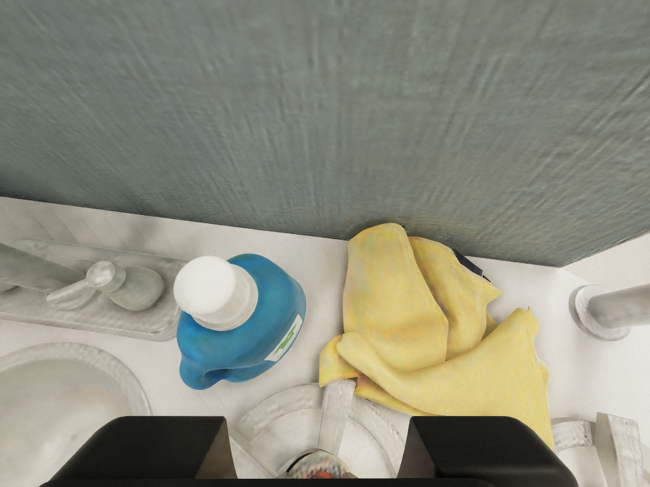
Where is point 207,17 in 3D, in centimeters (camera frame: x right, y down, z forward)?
(-3.6, -7.1, 8.6)

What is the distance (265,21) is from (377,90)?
43 mm

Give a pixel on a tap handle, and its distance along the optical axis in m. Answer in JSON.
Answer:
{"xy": [148, 290], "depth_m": 0.180}

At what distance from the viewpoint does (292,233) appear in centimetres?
23.2

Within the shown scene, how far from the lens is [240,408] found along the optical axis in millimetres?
184

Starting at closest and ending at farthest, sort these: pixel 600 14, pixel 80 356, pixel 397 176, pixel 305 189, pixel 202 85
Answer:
pixel 600 14
pixel 202 85
pixel 397 176
pixel 305 189
pixel 80 356

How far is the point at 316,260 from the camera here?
22.4cm

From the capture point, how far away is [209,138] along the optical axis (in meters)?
0.14

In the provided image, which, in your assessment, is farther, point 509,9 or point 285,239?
point 285,239

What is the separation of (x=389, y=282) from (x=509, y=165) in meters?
0.09

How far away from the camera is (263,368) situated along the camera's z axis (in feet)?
0.52

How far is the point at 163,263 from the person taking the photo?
0.20 metres

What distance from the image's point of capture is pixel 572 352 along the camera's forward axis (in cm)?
20.2

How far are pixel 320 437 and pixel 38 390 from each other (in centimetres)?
22.2

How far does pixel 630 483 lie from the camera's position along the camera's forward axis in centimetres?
15.3

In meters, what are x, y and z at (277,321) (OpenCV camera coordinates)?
(-0.021, 0.034, 0.120)

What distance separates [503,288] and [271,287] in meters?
0.19

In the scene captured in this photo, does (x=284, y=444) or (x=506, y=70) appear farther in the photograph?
(x=284, y=444)

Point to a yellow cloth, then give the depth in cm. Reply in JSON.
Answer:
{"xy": [399, 357], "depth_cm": 17.2}
